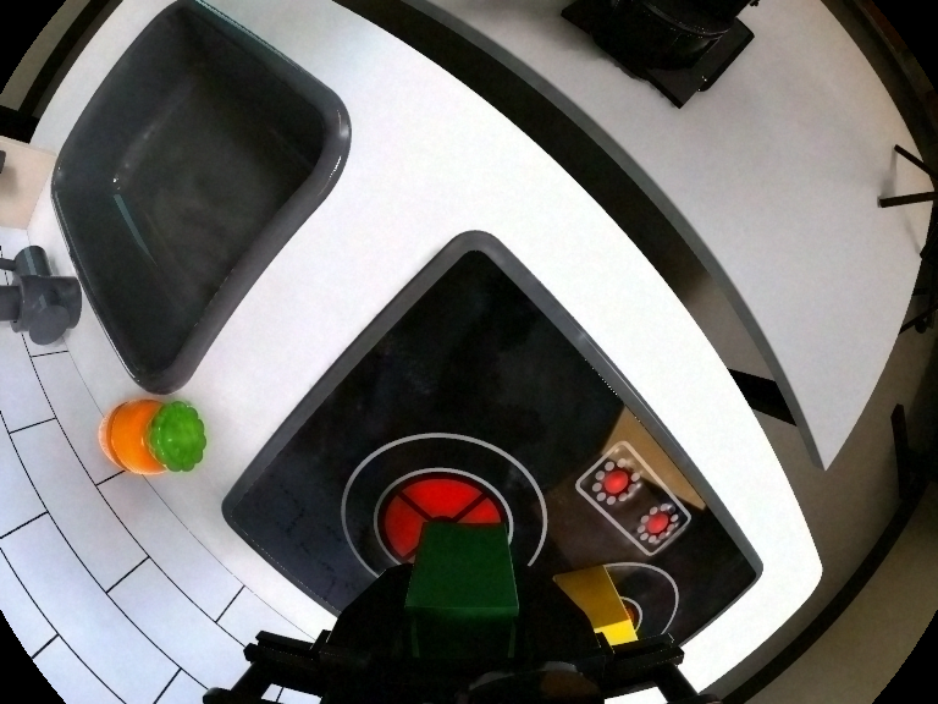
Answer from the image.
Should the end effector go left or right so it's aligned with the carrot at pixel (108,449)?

left

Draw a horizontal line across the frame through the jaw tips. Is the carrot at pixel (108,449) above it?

yes

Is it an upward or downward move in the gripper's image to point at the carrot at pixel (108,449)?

up

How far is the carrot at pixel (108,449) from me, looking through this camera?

4.4 in

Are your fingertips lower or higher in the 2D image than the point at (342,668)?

higher

